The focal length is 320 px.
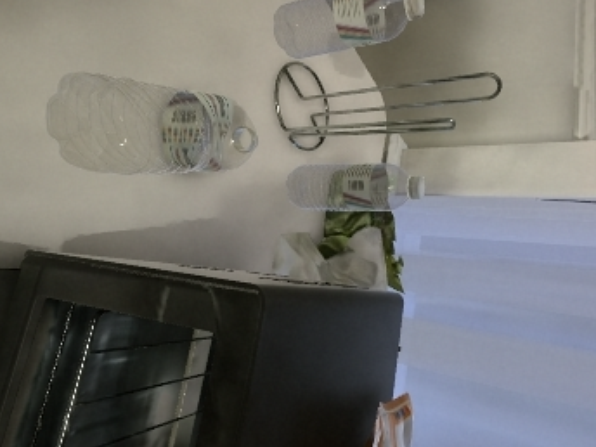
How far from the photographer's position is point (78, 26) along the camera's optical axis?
296 millimetres

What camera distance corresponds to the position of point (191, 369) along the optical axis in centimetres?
31.3

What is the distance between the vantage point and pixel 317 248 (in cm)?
52.9

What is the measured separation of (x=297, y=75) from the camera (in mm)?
487

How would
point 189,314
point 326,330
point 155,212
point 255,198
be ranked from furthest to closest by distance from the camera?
point 255,198 → point 155,212 → point 326,330 → point 189,314

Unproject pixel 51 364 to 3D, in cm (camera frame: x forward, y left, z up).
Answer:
(25.9, 14.9, -9.2)

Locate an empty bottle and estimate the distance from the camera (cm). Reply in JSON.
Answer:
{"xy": [158, 115], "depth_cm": 25.8}

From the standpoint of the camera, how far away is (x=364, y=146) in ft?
2.17

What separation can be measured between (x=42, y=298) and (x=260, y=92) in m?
0.31

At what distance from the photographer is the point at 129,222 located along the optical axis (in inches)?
12.94

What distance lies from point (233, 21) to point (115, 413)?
394mm

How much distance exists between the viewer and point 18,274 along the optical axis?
25.3 centimetres

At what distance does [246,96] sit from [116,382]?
12.30 inches

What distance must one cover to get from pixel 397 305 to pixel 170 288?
0.20m

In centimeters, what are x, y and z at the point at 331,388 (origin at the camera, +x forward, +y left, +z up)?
(20.9, -2.6, -10.7)

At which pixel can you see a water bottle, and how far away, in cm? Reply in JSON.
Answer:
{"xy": [310, 33], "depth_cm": 40.8}

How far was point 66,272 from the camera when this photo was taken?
0.23 metres

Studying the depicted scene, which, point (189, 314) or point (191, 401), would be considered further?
point (191, 401)

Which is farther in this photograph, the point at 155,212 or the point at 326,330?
the point at 155,212
